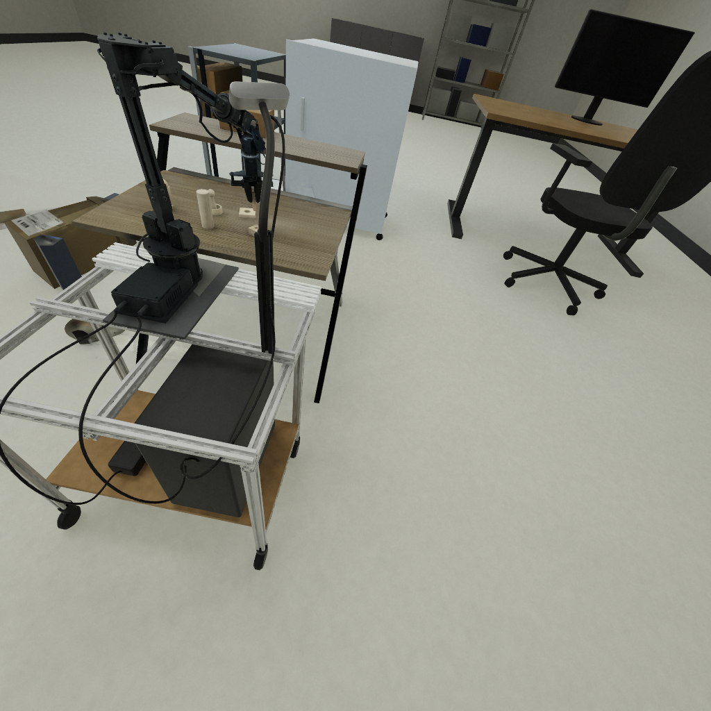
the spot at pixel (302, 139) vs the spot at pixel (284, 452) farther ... the spot at pixel (302, 139)
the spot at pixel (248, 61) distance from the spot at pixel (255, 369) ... 175.6 cm
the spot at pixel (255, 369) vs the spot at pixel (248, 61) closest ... the spot at pixel (255, 369)
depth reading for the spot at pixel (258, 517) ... 63.7 cm
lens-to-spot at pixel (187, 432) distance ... 55.0 cm
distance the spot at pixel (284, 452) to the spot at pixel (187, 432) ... 35.9 cm
